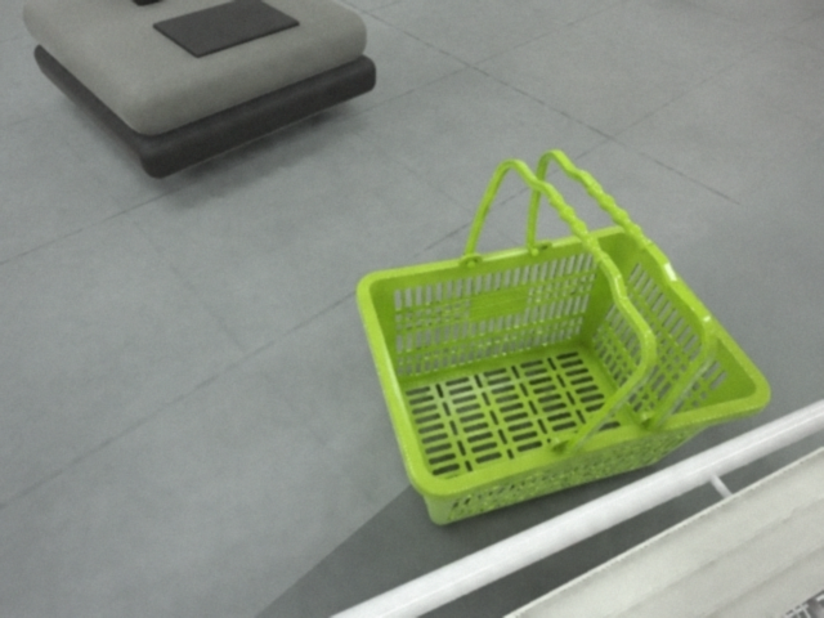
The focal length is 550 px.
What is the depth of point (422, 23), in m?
1.46
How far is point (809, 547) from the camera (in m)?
0.22
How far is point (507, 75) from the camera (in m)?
1.29
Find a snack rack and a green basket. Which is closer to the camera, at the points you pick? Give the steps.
Snack rack: pixel (650, 495), depth ≈ 24.1 cm
Green basket: pixel (645, 428), depth ≈ 48.0 cm
Depths: 24.1 < 48.0
Answer: snack rack
